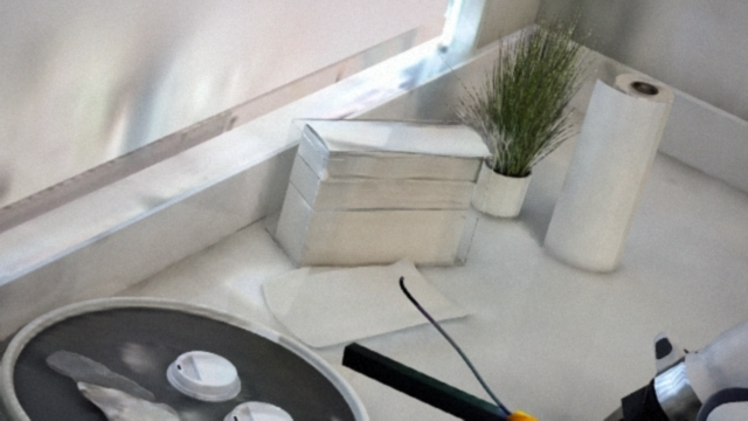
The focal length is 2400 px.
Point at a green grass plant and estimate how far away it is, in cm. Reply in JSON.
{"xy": [534, 115], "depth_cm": 350.0}
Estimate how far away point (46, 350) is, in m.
2.906
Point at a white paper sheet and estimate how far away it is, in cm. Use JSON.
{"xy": [368, 302], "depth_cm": 325.3}
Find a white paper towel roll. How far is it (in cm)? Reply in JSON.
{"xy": [574, 233], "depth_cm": 348.4}
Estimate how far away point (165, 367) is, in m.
2.938
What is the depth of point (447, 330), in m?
3.241
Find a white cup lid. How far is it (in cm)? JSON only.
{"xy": [189, 366], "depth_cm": 293.0}
